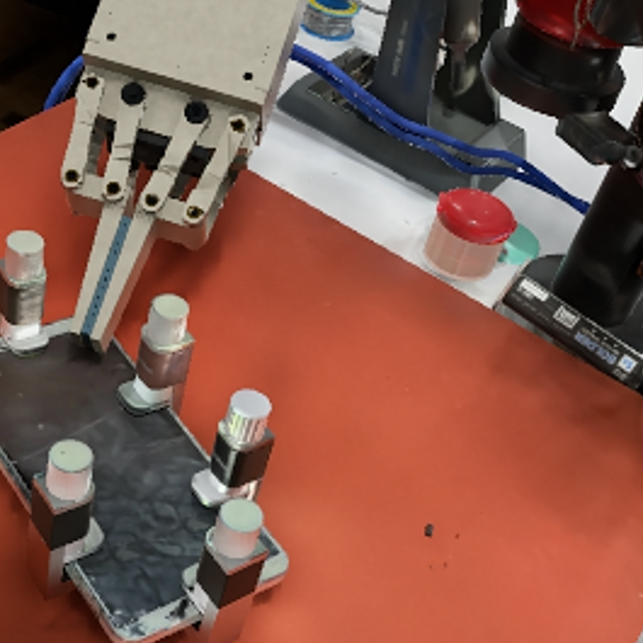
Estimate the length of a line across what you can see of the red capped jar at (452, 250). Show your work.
Actual span: about 3.9 cm
Edges: (425, 240), (492, 266)
Span in the image = sqrt((492 - 425)^2 + (266 - 240)^2) = 72 px
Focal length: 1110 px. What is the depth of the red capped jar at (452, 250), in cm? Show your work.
Distance from the camera = focal length * actual span / span in the image = 1110 * 3.9 / 72 = 60.1 cm
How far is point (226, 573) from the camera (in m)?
0.37
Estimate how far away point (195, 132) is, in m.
0.47
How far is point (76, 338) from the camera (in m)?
0.46
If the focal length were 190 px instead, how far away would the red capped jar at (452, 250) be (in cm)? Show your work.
Distance from the camera = focal length * actual span / span in the image = 190 * 3.9 / 72 = 10.3 cm
